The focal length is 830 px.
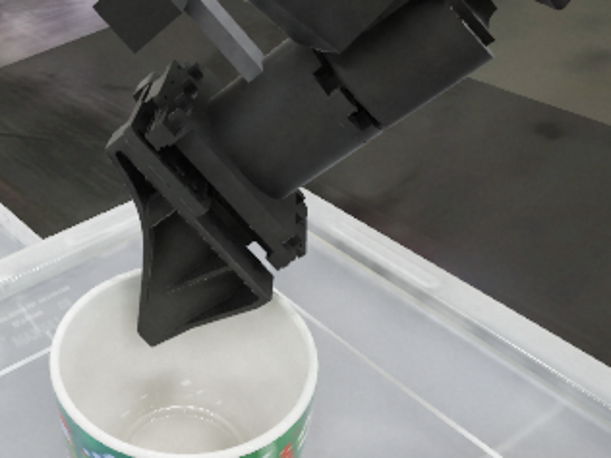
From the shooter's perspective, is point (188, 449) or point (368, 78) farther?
point (188, 449)

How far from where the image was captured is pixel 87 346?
40.9cm

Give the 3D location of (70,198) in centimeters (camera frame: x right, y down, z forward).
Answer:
(-49.1, -6.5, 168.6)

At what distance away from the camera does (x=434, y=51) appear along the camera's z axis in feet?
1.123

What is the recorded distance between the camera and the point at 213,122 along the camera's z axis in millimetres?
368

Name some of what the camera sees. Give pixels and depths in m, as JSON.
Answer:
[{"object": "white cup", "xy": [215, 414], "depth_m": 0.449}]

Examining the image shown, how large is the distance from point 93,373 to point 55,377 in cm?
6.9

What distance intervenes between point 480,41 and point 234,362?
201mm

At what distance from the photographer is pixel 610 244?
1.648m

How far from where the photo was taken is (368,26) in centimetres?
33.0

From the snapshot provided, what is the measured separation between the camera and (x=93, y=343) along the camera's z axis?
413 millimetres

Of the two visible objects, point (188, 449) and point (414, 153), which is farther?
point (414, 153)

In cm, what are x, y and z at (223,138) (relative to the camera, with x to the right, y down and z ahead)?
(-3.7, -3.9, 36.5)

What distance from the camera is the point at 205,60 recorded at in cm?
223.3

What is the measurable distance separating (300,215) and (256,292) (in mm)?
45

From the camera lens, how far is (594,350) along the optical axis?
1426 millimetres

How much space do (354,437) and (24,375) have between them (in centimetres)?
18.8
